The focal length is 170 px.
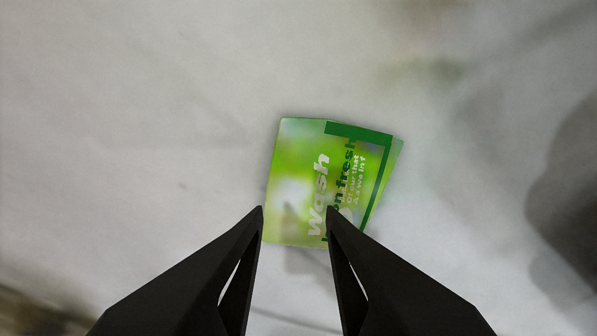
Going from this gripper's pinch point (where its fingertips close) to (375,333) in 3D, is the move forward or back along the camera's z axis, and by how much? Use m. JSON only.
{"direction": "back", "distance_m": 0.064}

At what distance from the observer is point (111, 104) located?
0.508 ft

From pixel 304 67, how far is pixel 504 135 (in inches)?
7.98

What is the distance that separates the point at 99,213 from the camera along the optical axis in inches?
7.48

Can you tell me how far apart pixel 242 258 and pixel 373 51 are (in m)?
0.180

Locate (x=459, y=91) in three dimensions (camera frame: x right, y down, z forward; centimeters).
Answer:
(14.3, -6.8, 15.6)

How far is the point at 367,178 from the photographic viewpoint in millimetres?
164

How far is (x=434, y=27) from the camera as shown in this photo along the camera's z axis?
140 mm

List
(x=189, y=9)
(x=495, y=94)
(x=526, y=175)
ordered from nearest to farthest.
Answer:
(x=189, y=9)
(x=495, y=94)
(x=526, y=175)

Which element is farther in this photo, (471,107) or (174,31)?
(471,107)

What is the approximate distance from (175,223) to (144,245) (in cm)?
5.3

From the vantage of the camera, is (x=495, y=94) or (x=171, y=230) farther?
(x=171, y=230)

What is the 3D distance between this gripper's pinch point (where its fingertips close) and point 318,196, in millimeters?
53

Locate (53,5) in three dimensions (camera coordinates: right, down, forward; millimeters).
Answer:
(-185, -123, 132)

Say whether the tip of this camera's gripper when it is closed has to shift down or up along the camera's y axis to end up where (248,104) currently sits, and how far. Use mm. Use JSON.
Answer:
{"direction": "up", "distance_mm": 86}

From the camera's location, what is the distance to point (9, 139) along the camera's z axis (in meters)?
0.163

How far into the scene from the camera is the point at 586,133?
0.170m

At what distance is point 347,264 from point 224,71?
6.64 inches

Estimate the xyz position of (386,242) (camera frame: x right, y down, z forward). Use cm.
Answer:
(10.5, 8.9, 20.9)

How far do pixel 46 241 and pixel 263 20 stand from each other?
1.101ft

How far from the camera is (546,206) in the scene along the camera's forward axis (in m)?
0.196

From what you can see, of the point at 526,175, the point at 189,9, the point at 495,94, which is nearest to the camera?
the point at 189,9

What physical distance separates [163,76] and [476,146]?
0.297 metres

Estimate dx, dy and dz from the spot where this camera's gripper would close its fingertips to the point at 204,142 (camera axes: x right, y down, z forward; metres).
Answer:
(-0.087, -0.054, 0.053)

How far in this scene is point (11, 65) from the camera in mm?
144

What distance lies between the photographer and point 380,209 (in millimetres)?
194

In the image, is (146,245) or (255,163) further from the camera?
(146,245)
